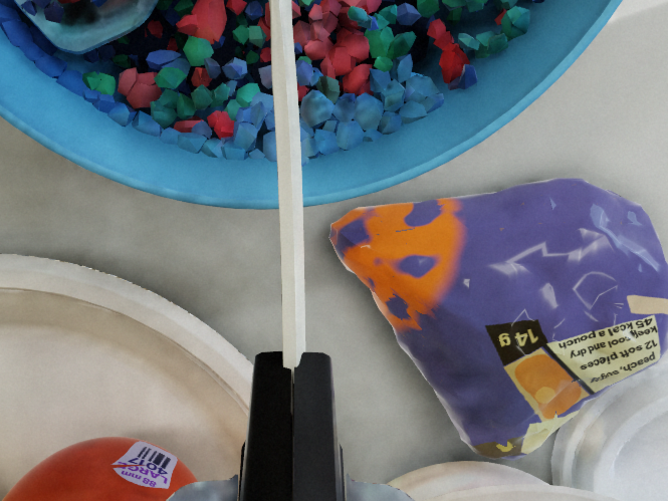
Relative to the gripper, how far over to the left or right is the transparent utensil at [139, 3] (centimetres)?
3.5 centimeters to the left
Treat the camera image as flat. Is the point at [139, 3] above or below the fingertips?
above
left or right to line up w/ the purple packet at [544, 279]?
right
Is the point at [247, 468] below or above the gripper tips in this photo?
below
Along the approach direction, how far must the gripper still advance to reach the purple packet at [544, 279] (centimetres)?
7.1 centimeters
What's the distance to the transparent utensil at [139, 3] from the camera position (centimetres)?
14.9 centimeters
